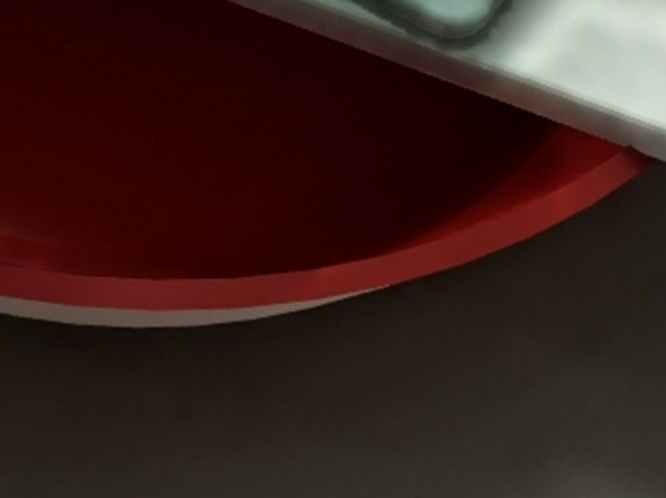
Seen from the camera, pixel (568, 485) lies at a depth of thirty-six centimetres.
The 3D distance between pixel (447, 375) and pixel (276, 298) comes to six centimetres.
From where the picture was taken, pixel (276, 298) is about thirty-two centimetres away.
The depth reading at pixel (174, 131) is thirty-nine centimetres.
